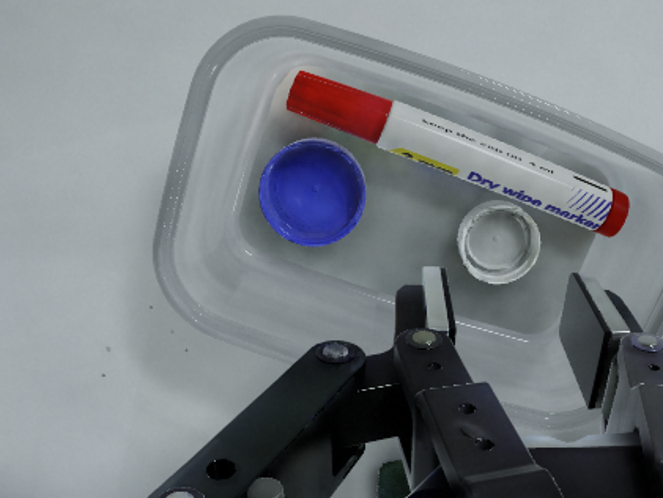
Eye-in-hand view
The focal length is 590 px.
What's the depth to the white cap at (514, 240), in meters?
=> 0.236 meters
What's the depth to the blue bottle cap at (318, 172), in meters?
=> 0.225 meters
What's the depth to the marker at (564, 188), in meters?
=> 0.214 meters
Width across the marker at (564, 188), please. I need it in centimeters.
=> 1.8 centimeters
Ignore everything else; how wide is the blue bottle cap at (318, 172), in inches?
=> 1.6 inches
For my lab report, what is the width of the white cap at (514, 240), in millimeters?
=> 33 millimeters
